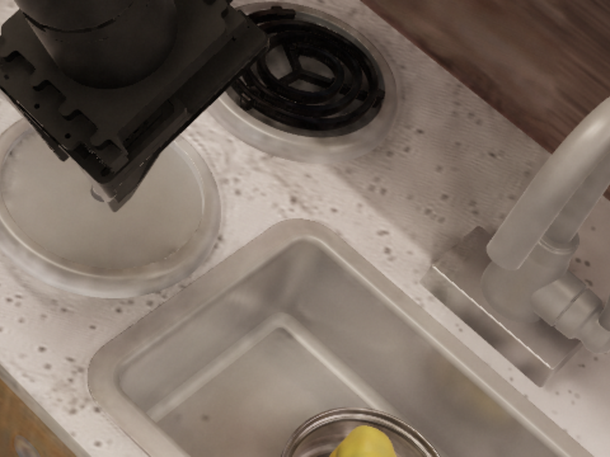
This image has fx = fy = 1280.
I want to know how far the surface at (234,207) is from the camera.

Roughly 74.1 centimetres

Give me the range from the camera to the surface at (181,57).

Roughly 54.1 centimetres

Work out how far the surface at (153,262) is from the surface at (338,226).

Roughly 12.0 centimetres

Does the camera see the surface at (191,22) at a greater distance than the surface at (153,262)? Answer yes or no.

No

From where the camera sits, does the surface at (420,187) lie nearer than the surface at (65,13)? Answer yes or no.

No

What's the distance to the surface at (338,226) from the camera position?

Roughly 75.4 centimetres

